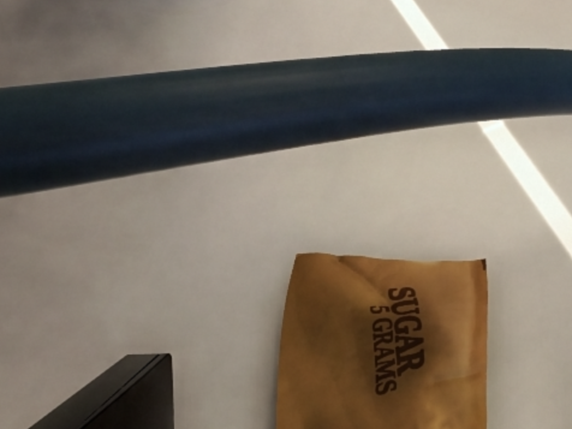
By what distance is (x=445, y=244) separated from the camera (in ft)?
0.42

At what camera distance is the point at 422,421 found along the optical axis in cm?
10.4

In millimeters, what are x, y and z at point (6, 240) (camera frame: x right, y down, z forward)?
(-68, 6, 149)

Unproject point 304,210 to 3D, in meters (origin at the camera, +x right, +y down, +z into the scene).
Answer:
(0.006, -0.001, 0.138)

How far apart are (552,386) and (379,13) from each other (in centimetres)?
12.5

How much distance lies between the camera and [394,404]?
0.351ft

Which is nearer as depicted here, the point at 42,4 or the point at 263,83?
the point at 263,83

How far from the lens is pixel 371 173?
0.14m

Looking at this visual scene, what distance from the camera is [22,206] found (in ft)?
0.50

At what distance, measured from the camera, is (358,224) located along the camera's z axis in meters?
0.13

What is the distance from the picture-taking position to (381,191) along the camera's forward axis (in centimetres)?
13.7

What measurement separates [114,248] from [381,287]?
0.07 metres

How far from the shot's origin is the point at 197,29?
17.5cm

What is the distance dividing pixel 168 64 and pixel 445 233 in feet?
0.33

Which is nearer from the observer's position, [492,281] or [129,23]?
[492,281]

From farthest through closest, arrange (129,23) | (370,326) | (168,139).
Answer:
(129,23) > (370,326) > (168,139)

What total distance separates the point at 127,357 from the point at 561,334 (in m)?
0.09
